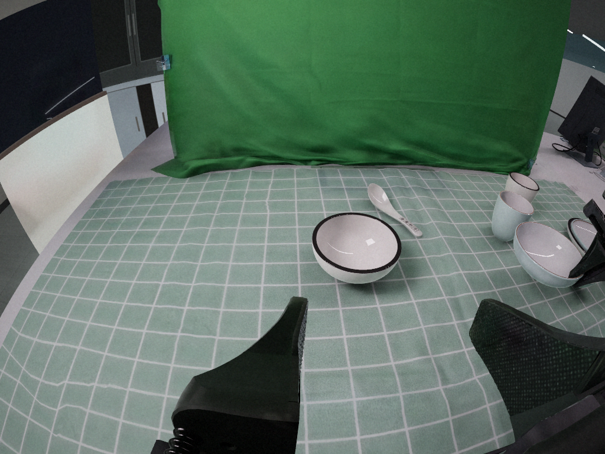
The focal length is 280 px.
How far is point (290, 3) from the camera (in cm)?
40.0
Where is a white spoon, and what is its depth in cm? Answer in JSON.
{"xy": [375, 194], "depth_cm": 48.7}
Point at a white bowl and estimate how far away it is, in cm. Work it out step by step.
Position in the image: (340, 256)
Edges: (312, 247), (401, 247)
Size in the image = 401 - 312 = 89 px
True size ≈ 10.9 cm
Distance = focal length × true size / size in the image = 280 × 10.9 / 89 = 34.3 cm
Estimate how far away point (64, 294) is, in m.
0.306
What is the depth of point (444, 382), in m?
0.234
